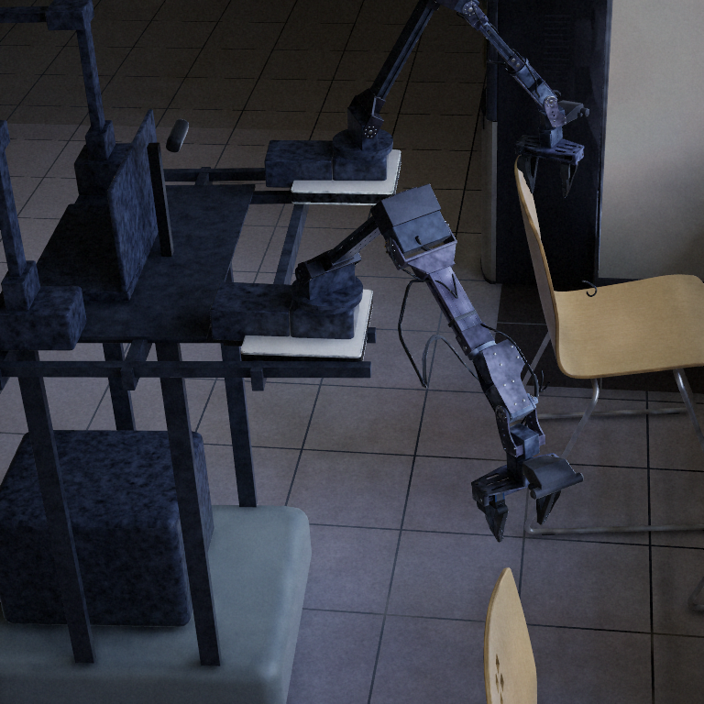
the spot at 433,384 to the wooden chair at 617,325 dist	0.74 m.
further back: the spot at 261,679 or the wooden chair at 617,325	The wooden chair at 617,325.
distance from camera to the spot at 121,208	2.69 m.
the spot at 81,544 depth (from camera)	3.07 m.
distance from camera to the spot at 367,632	3.44 m.
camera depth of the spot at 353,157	3.02 m.
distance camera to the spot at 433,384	4.25 m.
